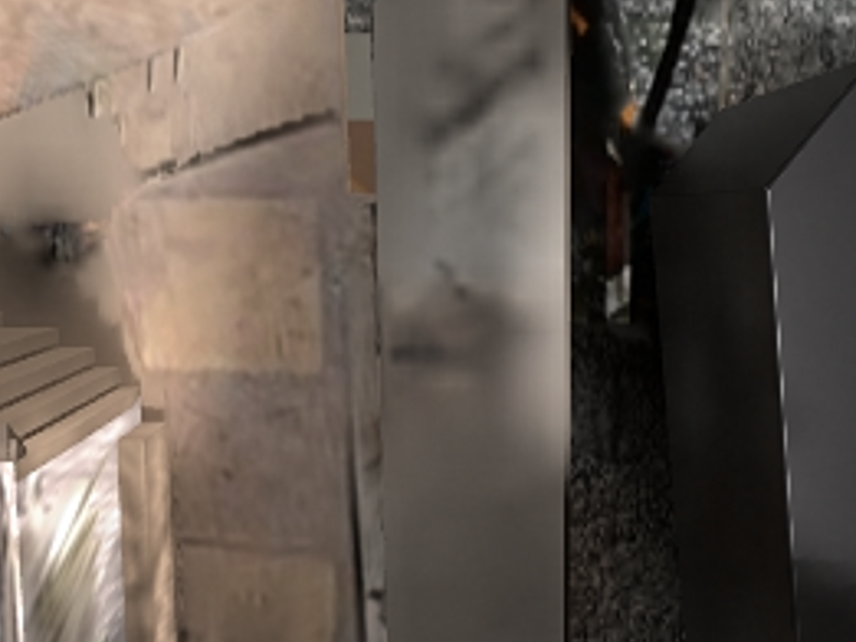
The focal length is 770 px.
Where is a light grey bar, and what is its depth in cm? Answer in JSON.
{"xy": [437, 37], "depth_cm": 13.5}
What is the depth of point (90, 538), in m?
0.13
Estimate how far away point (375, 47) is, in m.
0.14
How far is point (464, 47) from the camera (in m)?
0.14
